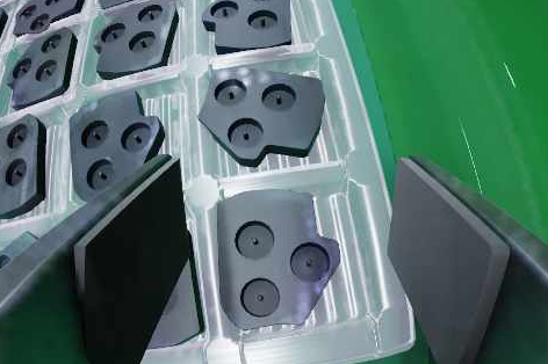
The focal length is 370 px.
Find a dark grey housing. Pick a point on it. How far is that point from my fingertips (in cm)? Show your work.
Where the fingertips would meet: pixel (289, 206), depth ≈ 9.8 cm
Dark grey housing: pixel (260, 226), depth ≈ 12.9 cm
Ahead = object depth - fingertip depth = 12.9 - 9.8 = 3.1 cm
Right of the fingertips ≈ -1.0 cm
Down from the fingertips ≈ 0.4 cm
Straight-line distance = √(ahead² + right² + down²) = √(3.1² + (-1.0)² + 0.4²) = 3.3 cm
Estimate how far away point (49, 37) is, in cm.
14.8
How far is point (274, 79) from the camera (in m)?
0.138
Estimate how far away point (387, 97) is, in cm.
15.1
